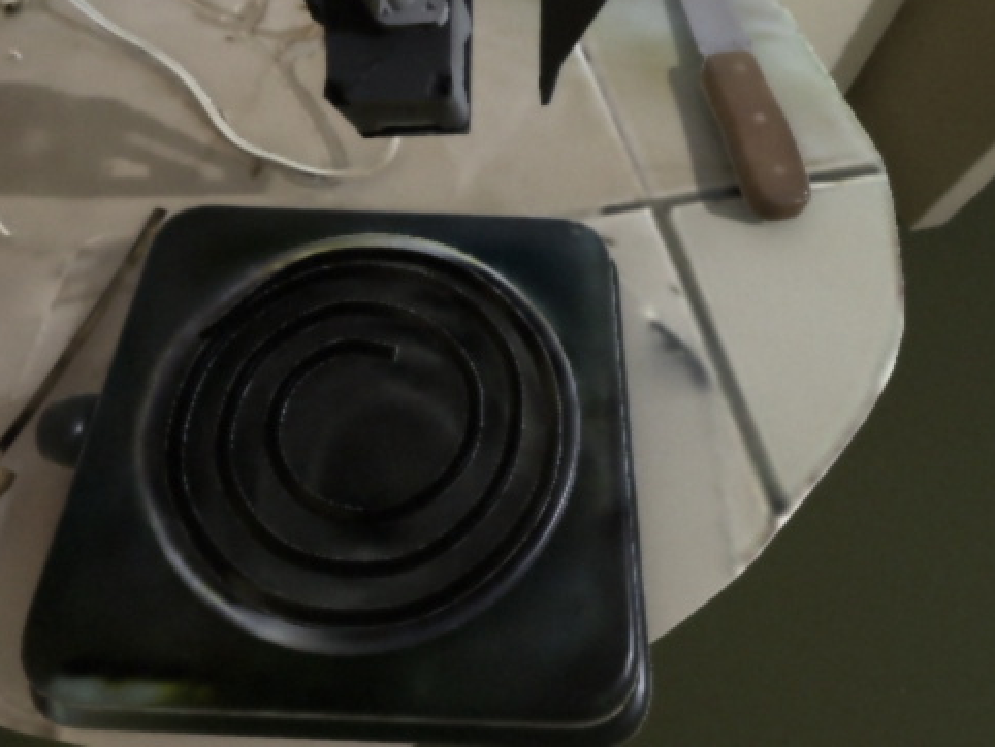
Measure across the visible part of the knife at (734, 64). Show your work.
Real size: about 3.4 cm
Edges: (700, 78), (756, 57)
Size in pixels = sqrt((756 - 700)^2 + (78 - 57)^2) = 60 px
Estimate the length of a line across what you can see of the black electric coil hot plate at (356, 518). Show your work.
Real size: about 22.9 cm
Edges: (54, 465), (635, 485)
Size in pixels = sqrt((635 - 54)^2 + (485 - 465)^2) = 581 px
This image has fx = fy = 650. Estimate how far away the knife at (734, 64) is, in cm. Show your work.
Depth = focal length * real size / size in pixels = 650 * 3.4 / 60 = 36.8 cm
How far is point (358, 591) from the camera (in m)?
0.220
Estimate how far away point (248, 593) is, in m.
0.210
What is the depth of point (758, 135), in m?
0.351
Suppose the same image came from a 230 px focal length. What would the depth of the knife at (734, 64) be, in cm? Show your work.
Depth = focal length * real size / size in pixels = 230 * 3.4 / 60 = 13.0 cm
